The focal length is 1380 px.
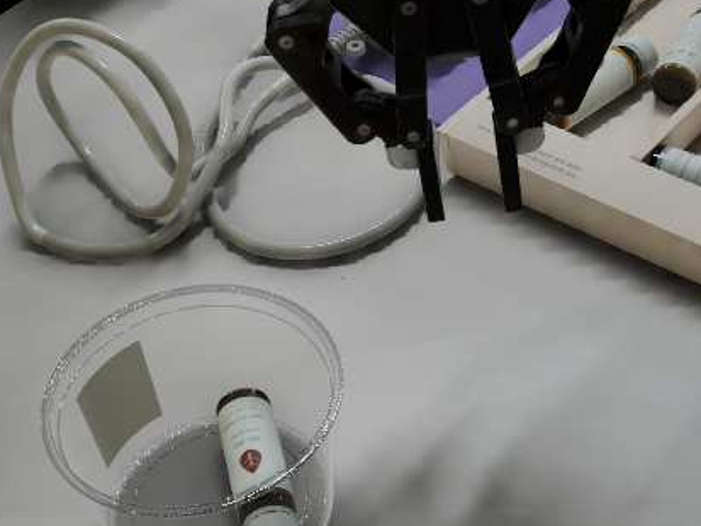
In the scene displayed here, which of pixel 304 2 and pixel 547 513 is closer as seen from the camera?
pixel 304 2

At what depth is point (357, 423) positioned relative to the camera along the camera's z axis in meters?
0.609

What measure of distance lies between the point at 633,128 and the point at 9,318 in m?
0.335

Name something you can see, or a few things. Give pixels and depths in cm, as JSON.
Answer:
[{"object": "clear plastic cup", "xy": [228, 338], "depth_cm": 58.7}, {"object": "coiled white cable", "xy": [182, 173], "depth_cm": 68.1}]

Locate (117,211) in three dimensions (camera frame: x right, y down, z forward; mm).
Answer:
(-123, -27, 729)

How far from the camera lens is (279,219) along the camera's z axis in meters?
0.712

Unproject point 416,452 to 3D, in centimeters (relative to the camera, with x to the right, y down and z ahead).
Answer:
(2.8, 8.1, 59.5)

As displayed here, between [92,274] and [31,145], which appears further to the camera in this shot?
[31,145]

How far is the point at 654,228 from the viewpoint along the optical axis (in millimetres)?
640

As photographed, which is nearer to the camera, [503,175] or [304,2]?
[304,2]

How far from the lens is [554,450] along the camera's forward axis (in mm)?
588

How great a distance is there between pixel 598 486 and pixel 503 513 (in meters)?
0.042

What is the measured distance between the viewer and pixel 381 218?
27.80 inches

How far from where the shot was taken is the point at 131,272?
694 mm

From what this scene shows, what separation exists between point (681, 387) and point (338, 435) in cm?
15.2

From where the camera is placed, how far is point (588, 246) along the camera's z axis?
0.677 metres

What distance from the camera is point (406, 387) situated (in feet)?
2.040

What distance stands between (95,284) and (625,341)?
0.261 m
